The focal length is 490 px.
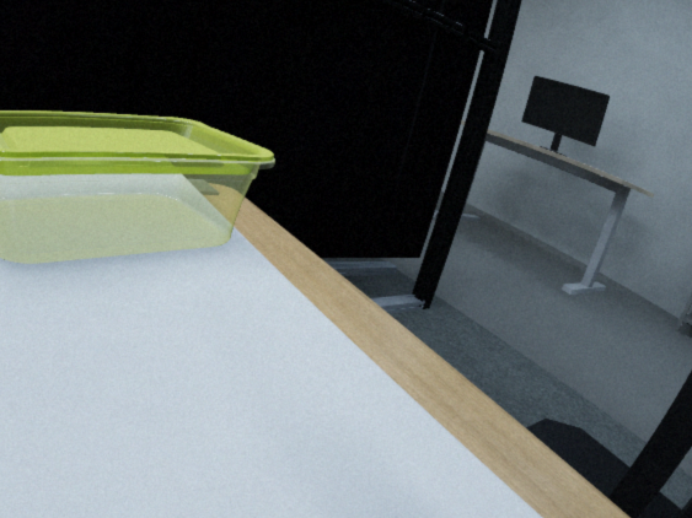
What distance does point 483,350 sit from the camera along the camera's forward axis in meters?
1.682

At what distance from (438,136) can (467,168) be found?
8.53 inches

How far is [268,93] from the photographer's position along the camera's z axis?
1.182 metres

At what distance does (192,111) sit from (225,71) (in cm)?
12.4

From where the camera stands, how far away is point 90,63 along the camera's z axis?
0.906 m

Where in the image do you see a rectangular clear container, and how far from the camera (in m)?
(25, 208), 0.158 m

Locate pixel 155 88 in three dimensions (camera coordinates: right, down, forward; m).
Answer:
(-0.430, -0.396, 1.011)

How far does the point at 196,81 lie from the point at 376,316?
39.03 inches

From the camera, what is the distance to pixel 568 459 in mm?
767

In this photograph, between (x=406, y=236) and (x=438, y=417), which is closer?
(x=438, y=417)

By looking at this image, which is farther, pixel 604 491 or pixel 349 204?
pixel 349 204

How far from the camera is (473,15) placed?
1418 millimetres

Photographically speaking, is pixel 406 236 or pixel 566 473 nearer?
pixel 566 473

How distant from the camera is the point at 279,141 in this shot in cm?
127.2

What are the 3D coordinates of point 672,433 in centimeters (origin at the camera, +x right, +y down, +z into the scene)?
(38.4, 19.6, 45.2)

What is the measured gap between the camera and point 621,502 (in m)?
0.492

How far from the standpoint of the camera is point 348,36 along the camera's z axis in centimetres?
122.1

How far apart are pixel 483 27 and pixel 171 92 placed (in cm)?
106.1
